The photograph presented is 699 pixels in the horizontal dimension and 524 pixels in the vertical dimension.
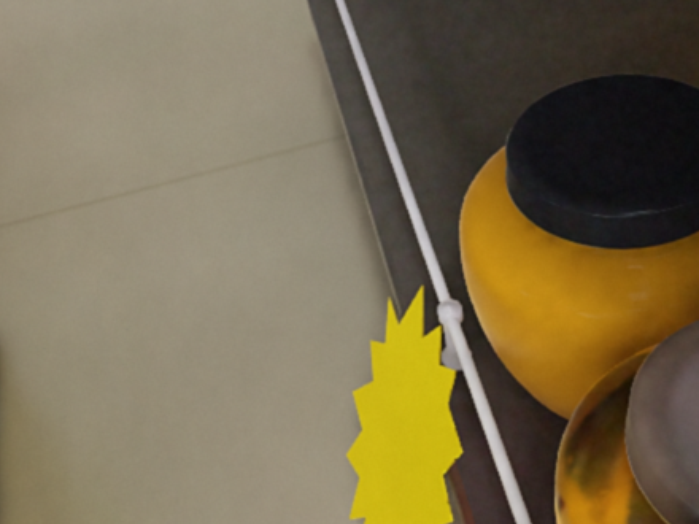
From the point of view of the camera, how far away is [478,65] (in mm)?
646

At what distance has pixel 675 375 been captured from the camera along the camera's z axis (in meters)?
0.301

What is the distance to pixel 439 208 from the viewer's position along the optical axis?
561mm

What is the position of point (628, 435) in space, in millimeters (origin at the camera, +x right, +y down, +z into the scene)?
(83, 53, 302)

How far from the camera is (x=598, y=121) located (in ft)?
1.259

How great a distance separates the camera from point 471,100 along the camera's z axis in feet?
2.043

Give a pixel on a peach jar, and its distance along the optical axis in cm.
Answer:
[688, 494], 27.4 cm

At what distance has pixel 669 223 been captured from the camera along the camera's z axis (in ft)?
1.150

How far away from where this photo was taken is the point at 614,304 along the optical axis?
1.187 ft

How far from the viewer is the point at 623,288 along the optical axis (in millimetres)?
362
